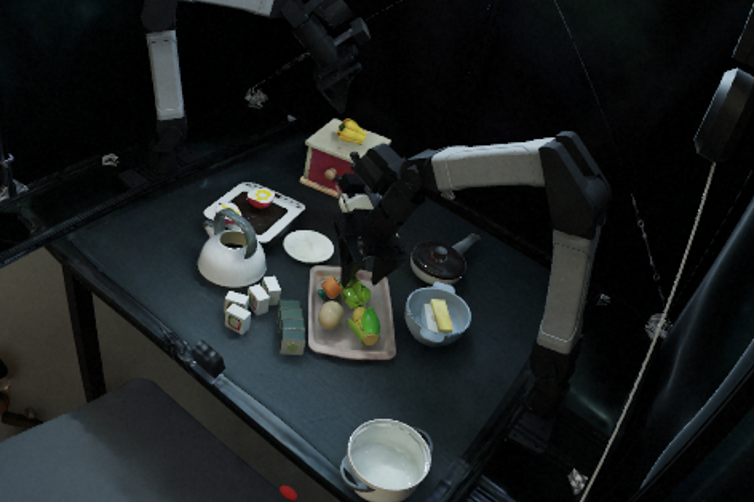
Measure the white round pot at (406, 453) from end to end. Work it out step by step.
Real span ~ 11.4 cm
Edge pixels: (347, 447), (424, 476)
Apparent span = sqrt((424 - 347)**2 + (476 - 447)**2) = 82 px
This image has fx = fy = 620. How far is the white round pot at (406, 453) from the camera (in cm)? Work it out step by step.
Depth = focal length * real span / apparent span = 620 * 11.4 / 82 = 86.2 cm
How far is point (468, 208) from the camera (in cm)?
140.1
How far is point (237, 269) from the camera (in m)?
1.067
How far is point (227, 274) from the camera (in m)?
1.068
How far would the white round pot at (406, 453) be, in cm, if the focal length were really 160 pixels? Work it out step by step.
Depth = focal length * real span / apparent span = 160 * 11.4 / 82 = 22.2 cm
